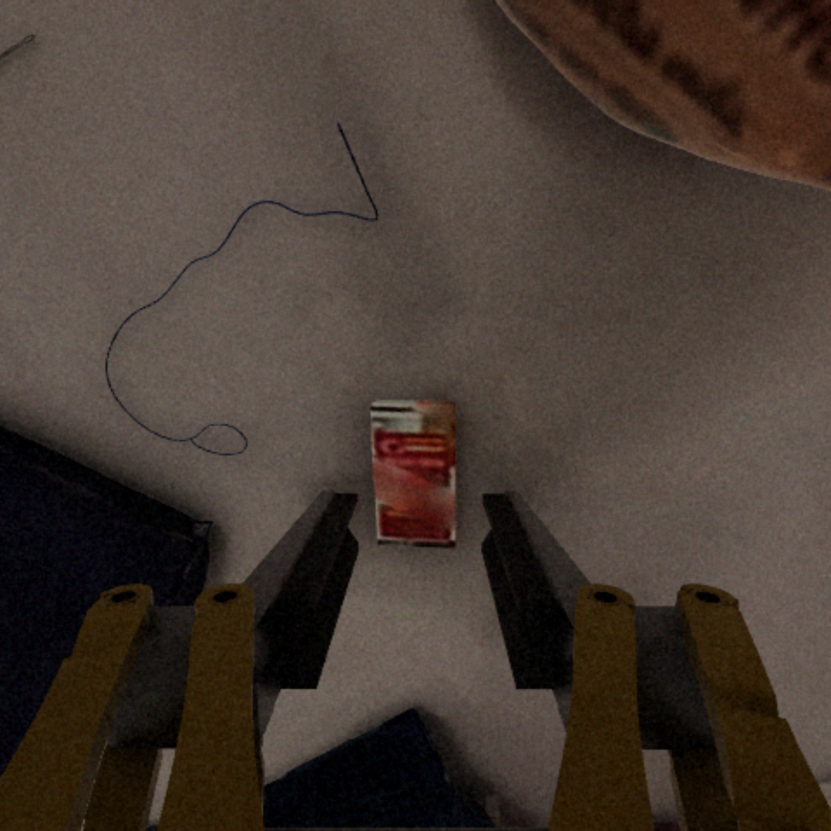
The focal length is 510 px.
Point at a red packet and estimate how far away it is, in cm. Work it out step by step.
Pixel: (430, 438)
Edge pixels: (374, 474), (455, 473)
Size in pixels = √((455 − 374)² + (474 − 473)²) = 81 px
Real size ≈ 2.8 cm
Depth = focal length × real size / size in pixels = 510 × 2.8 / 81 = 17.6 cm
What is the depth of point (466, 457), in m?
0.177
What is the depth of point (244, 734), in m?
0.060
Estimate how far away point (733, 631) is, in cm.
8.2
